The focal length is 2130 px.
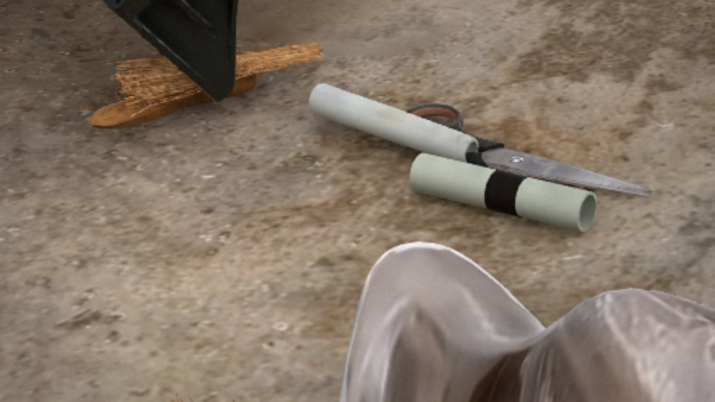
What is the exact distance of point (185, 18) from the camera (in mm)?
1016

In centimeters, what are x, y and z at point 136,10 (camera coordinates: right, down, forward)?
(-10.2, -8.8, 98.5)

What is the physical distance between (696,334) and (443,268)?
0.127 m

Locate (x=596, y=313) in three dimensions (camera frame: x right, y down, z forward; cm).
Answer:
(6.8, 3.2, 60.3)

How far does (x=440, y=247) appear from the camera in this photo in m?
0.696

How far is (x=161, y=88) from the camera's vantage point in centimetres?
104.8

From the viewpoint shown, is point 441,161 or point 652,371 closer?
point 652,371

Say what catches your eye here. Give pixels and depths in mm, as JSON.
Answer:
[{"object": "short grey tube", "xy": [460, 186], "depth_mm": 952}]

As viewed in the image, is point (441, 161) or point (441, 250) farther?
point (441, 161)

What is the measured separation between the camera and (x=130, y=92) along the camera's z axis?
1041 millimetres

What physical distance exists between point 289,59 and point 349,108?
6.9cm

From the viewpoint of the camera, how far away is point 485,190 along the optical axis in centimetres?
94.5

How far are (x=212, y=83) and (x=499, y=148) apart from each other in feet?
0.481

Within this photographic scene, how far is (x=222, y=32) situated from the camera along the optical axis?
102.8cm

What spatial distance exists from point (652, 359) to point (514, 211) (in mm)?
367

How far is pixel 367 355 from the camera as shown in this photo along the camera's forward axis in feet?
2.268

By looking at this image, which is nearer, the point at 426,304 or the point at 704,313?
the point at 704,313

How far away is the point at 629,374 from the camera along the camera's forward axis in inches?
22.69
